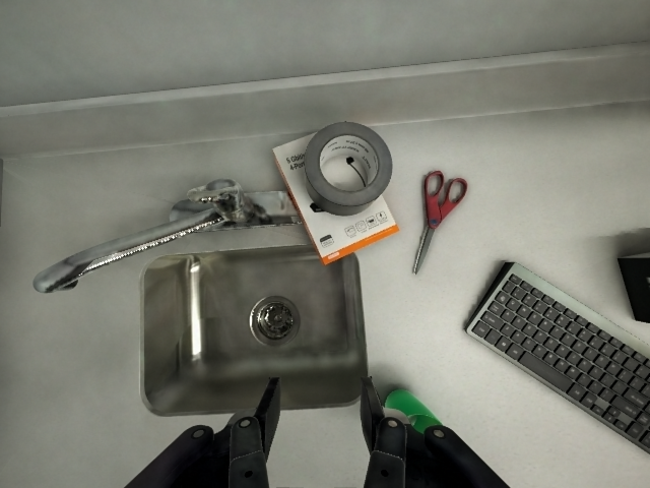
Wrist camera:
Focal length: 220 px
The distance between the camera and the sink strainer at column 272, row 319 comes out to 0.555 m.
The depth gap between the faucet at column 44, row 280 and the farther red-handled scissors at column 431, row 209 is 0.133 m.
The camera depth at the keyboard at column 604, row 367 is 0.337 m.
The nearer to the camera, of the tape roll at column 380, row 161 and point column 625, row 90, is the tape roll at column 380, row 161.
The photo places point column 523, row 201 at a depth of 0.376 m.
